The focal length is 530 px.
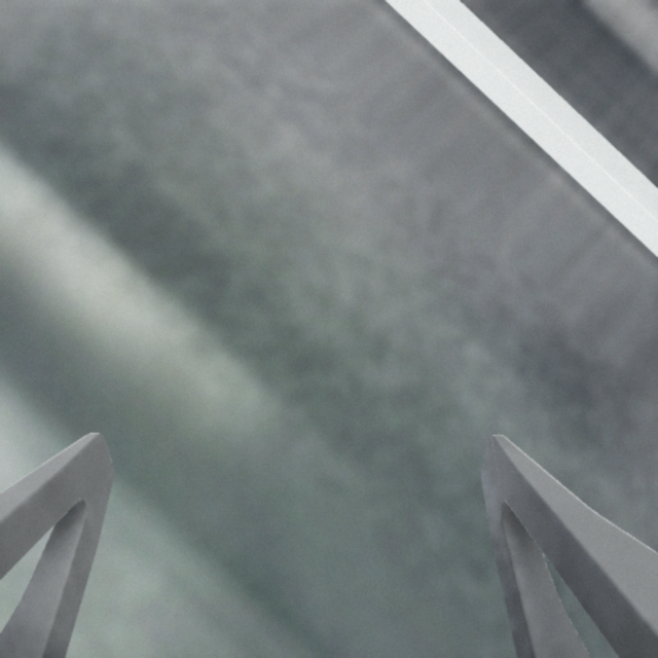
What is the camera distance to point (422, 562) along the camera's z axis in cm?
66.9

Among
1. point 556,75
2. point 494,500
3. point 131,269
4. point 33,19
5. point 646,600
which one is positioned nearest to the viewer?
point 646,600

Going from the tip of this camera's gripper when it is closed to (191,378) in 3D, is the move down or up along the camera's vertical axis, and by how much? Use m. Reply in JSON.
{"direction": "down", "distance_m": 0.032}

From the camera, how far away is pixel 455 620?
2.176 feet

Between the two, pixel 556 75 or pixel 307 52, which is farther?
pixel 556 75

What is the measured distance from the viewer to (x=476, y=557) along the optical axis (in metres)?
0.688

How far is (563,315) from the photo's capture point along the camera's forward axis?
2.647 ft

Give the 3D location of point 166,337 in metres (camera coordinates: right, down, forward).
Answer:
(-0.201, 0.011, 0.656)

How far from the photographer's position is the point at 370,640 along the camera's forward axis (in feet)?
2.079

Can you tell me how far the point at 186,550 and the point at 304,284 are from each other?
1.171ft

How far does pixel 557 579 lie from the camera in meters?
0.708

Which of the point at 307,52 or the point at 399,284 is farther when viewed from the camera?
the point at 307,52

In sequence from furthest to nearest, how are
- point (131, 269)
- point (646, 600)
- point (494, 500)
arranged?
1. point (131, 269)
2. point (494, 500)
3. point (646, 600)

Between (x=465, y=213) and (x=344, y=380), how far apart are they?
1.064ft

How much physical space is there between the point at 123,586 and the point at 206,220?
0.448m

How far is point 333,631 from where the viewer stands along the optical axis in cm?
62.6

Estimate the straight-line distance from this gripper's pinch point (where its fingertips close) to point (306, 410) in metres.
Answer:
0.557

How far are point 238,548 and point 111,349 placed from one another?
28.0 cm

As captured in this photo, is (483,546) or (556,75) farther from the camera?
(556,75)

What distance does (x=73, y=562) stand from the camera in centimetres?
11.0

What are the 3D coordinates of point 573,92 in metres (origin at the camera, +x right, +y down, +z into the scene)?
(0.422, -0.409, 0.917)

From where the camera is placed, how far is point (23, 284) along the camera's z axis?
630mm

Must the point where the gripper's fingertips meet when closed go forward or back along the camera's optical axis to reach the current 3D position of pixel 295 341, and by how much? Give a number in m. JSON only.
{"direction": "forward", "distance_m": 0.569}

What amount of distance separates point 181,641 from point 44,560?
0.571 metres

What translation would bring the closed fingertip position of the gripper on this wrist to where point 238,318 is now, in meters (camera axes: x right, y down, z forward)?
(-0.109, -0.043, 0.557)

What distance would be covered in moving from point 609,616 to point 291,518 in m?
0.606

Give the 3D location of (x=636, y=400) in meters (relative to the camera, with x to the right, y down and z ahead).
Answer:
(0.466, 0.108, 0.804)
